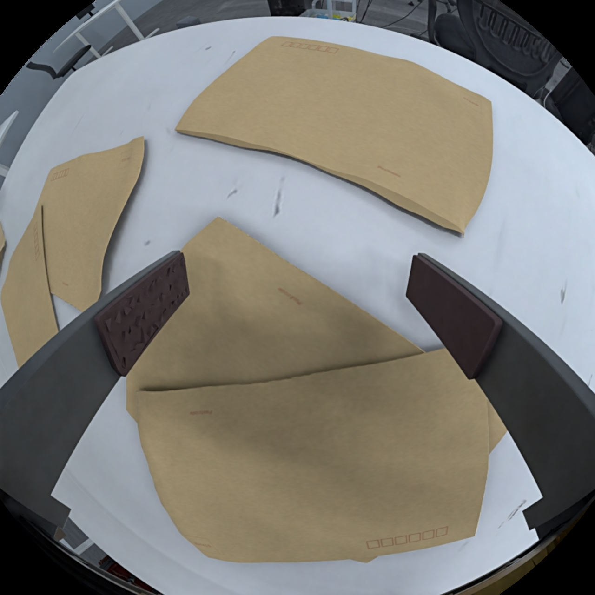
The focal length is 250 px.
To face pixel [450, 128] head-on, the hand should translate 11.3 cm right and 9.0 cm up.
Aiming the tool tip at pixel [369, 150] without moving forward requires 4.5 cm right and 5.9 cm up.
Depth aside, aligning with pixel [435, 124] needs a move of 10.1 cm right and 9.1 cm up.
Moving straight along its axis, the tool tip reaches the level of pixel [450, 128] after 7.9 cm.
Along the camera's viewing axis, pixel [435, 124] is 13.1 cm out.
